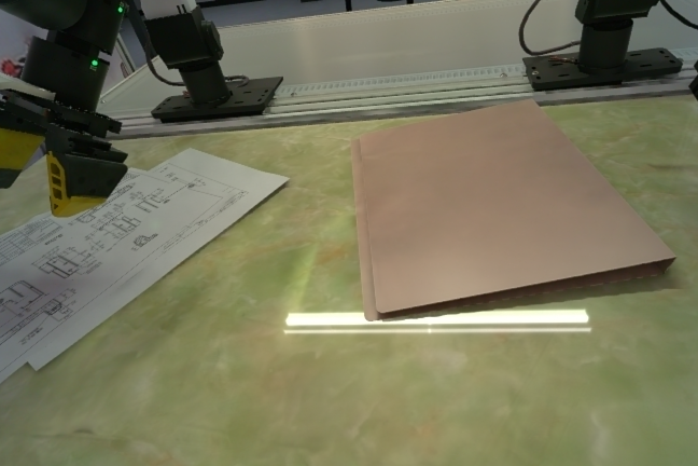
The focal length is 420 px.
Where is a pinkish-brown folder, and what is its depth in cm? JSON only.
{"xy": [493, 215], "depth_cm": 39.8}
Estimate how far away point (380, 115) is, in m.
0.663
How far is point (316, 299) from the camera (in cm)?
36.3
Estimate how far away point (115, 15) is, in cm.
37.3
